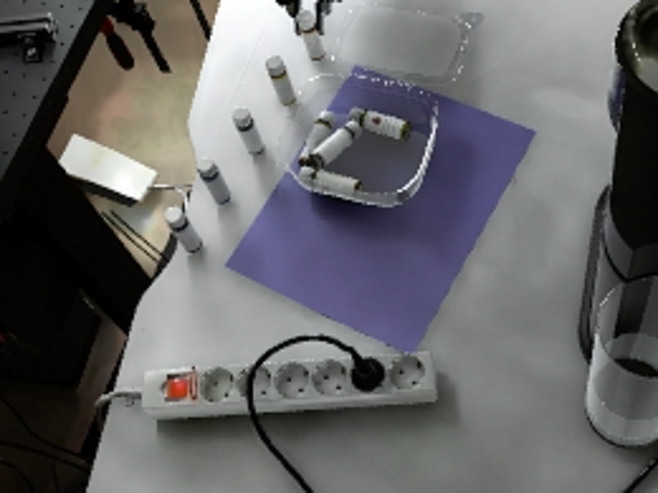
From the camera's viewpoint, is the clear plastic lid at (428,46) closer in than the white power strip at (272,395)?
Answer:
no
Which of these is closer to the viewer: point (651,461) or point (499,165)?
Answer:
From the camera's viewpoint, the closer of point (651,461) and point (499,165) is point (651,461).
Say which is nearer to the lens: point (312,259) or point (62,241).
Answer:
Measured from the camera, the closer of point (312,259) and point (62,241) is point (312,259).
Quick check: how far is the clear plastic lid at (428,46) from the white power strip at (272,395)? Use m.
Answer:
The distance of the clear plastic lid at (428,46) from the white power strip at (272,395) is about 0.496 meters.
For this image, determine the depth of point (13,54). Use m.
Answer:
The camera's distance to point (13,54) comes out to 1.384 meters.
Depth estimate for point (590,249), please. Use m.
Answer:
Judging by eye, point (590,249) is 1.120 meters from the camera.
Estimate how far from the lens point (315,36) is. Use m.
Answer:
Point (315,36) sits 1.276 meters from the camera.
